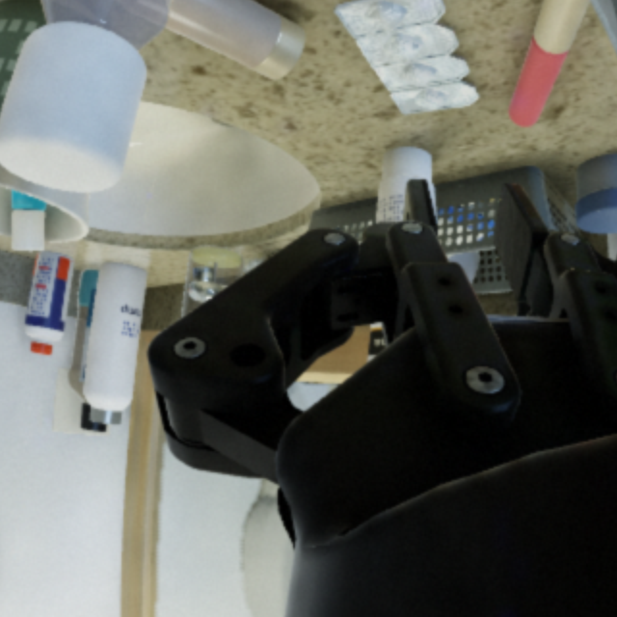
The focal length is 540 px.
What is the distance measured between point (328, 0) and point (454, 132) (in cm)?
13.9

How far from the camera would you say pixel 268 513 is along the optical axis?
2.267 ft

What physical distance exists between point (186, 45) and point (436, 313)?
218mm

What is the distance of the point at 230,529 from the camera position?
739 millimetres

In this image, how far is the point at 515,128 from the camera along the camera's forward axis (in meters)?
0.30

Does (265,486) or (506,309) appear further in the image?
(265,486)

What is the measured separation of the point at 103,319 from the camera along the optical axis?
2.516 feet

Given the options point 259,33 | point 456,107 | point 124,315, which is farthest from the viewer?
point 124,315

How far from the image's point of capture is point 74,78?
9.7cm

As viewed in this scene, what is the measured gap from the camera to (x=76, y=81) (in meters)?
0.10

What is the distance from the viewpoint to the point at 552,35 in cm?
18.4

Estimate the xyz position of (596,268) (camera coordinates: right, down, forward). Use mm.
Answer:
(65, -7, 109)

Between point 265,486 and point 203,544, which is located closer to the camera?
point 265,486

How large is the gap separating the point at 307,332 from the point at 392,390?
0.05 meters

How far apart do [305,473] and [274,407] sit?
0.02 metres

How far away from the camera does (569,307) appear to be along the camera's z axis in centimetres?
9.6

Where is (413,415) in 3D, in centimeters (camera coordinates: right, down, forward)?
(1.6, 1.6, 7.9)

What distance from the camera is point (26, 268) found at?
817 mm

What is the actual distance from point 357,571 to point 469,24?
0.23 m

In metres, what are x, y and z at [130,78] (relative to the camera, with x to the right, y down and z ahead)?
(-0.041, -0.051, 0.108)

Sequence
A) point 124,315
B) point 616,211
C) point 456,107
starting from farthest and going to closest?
point 124,315, point 616,211, point 456,107

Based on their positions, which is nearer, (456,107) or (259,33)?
(259,33)

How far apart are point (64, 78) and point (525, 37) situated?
206 millimetres
